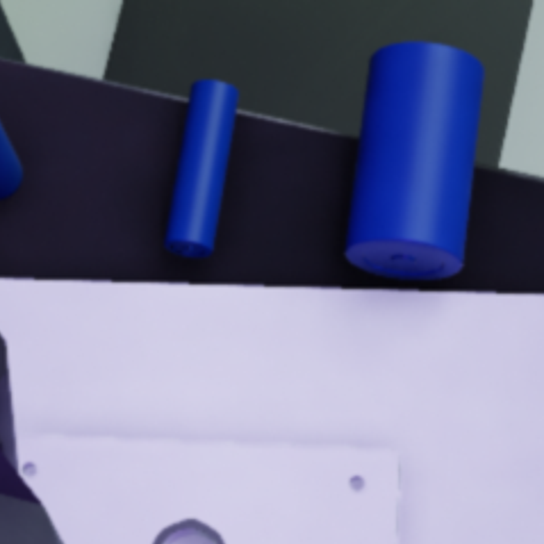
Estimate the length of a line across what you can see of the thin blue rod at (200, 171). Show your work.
True size: about 5.2 cm
Opposite edges: (186, 256), (216, 79)
Size in the image = sqrt((216 - 186)^2 + (256 - 79)^2) = 180 px
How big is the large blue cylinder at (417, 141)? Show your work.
True size: about 6.6 cm
Opposite edges: (401, 279), (430, 43)
Size in the image = sqrt((430 - 401)^2 + (279 - 43)^2) = 238 px
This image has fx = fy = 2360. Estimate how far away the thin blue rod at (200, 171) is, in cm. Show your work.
Depth = focal length * true size / size in the image = 2360 * 5.2 / 180 = 68.2 cm
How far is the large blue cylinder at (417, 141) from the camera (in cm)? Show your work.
Depth = focal length * true size / size in the image = 2360 * 6.6 / 238 = 65.4 cm
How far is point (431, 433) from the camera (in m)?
0.65
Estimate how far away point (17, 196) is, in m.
0.69
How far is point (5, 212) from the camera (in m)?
0.69
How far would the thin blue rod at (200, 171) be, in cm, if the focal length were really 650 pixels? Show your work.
Depth = focal length * true size / size in the image = 650 * 5.2 / 180 = 18.8 cm
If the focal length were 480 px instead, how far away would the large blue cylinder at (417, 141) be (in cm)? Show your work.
Depth = focal length * true size / size in the image = 480 * 6.6 / 238 = 13.3 cm
